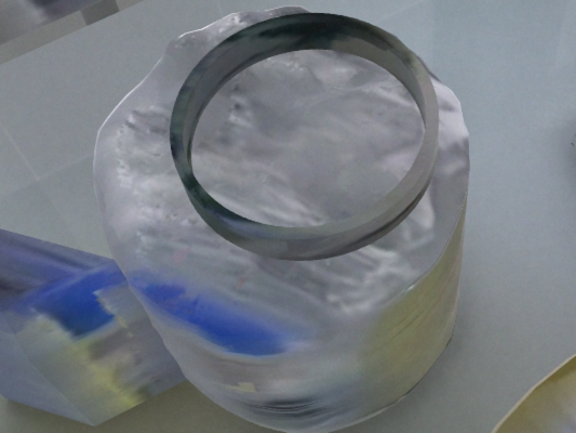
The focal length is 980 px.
the spot at <415, 151> / the tape roll at <228, 224> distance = 2.8 inches
the tape roll at <228, 224>-the spot at <307, 429> closer to camera = the tape roll at <228, 224>
camera-to-spot at <7, 310> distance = 12.1 inches
